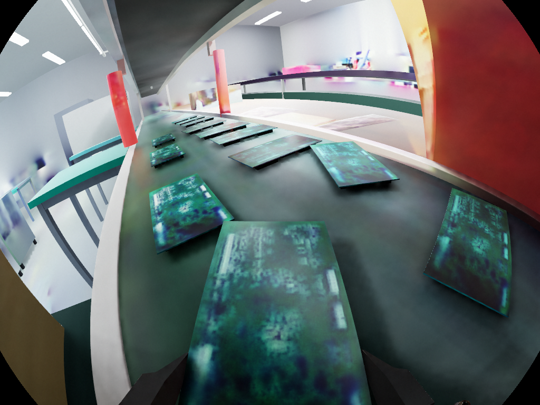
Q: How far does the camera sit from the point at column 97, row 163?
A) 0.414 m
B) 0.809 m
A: B
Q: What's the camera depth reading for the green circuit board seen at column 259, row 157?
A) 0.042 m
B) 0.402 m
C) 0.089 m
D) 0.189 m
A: B
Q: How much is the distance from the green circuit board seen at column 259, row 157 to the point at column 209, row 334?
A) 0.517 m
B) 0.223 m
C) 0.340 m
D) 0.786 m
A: C
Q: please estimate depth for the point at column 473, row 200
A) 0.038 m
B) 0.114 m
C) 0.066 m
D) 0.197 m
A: D
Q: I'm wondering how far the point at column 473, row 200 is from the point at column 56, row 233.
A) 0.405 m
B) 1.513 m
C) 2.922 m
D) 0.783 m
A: B
